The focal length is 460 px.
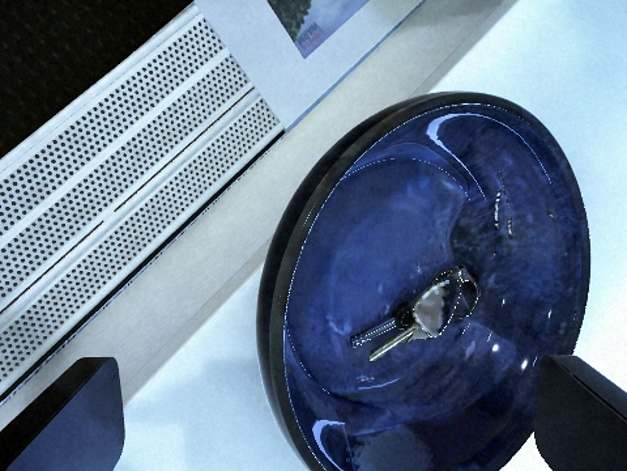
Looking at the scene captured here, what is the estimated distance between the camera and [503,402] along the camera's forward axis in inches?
10.15

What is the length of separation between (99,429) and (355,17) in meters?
0.410

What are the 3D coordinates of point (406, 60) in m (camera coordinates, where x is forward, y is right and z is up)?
(0.362, 0.073, 0.136)

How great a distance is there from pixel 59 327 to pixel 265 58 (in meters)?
0.263

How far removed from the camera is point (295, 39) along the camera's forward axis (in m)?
0.389

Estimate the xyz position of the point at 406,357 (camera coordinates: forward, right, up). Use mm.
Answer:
(267, 54, -70)

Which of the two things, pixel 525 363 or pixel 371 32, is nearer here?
pixel 525 363

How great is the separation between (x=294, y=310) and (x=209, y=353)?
45 mm

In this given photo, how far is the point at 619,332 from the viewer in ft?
1.384

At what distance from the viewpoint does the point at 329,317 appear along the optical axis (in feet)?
0.785

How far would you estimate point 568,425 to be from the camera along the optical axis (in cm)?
8.5

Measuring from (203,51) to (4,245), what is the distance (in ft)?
0.650

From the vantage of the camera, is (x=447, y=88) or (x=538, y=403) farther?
(x=447, y=88)

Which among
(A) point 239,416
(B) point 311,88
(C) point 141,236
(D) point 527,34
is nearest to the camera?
(A) point 239,416

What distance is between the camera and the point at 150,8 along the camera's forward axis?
2.833 feet

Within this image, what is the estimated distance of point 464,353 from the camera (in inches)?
10.74

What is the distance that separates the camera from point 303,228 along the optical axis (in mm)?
158
